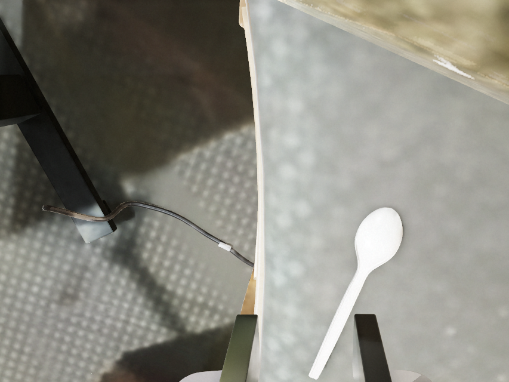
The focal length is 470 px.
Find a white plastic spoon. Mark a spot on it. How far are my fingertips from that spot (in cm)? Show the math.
Where the fingertips would meet: at (305, 340), depth ≈ 16.1 cm
White plastic spoon: at (371, 242), depth ≈ 38.0 cm
Forward = object depth - fingertip depth = 38.0 - 16.1 = 21.9 cm
Right of the fingertips ≈ 5.3 cm
Down from the fingertips ≈ -1.0 cm
Total distance = √(forward² + right² + down²) = √(21.9² + 5.3² + (-1.0)²) = 22.6 cm
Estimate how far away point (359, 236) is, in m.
0.384
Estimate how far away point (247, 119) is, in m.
0.986
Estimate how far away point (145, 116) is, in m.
0.982
